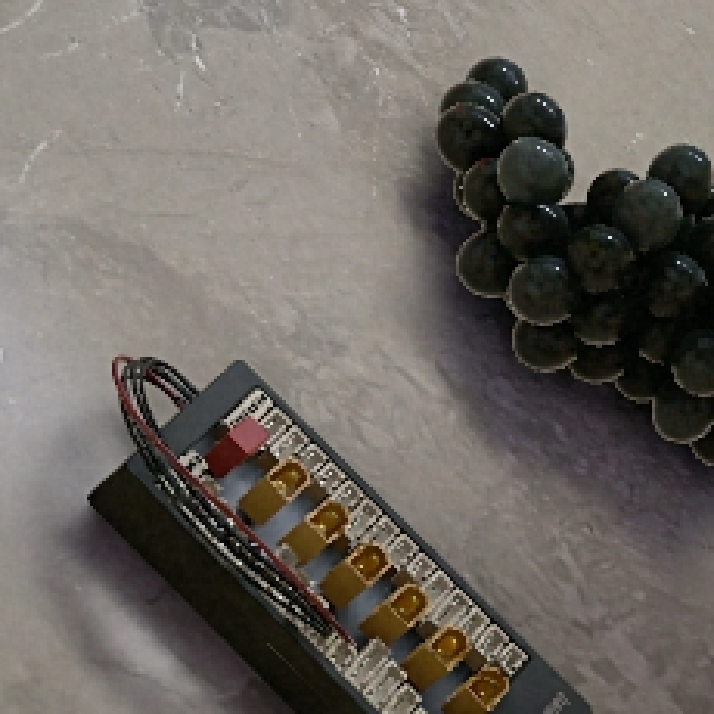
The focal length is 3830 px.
The depth at the point at (330, 389) is 107.2 centimeters.
The photo places the black power board at (293, 603) at a depth of 98.1 centimeters.
In this image, the depth of the point at (696, 473) is roughly 114.0 centimeters.
In camera coordinates, the point at (32, 339) has a depth of 101.9 centimeters.
The estimated depth of the point at (107, 544) from the camera is 99.1 centimeters.
The estimated distance from the point at (107, 544) to the black power board at (293, 603) is 5.2 centimeters.
The distance from the point at (370, 10) to the point at (76, 290) is 18.5 centimeters.
Measured from the camera, the point at (76, 290) is 103.8 centimeters away.
